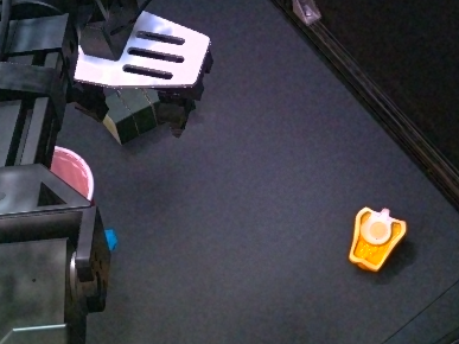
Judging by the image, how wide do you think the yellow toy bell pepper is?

4 cm

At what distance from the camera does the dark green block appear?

97 cm

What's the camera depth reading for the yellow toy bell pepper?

89 cm

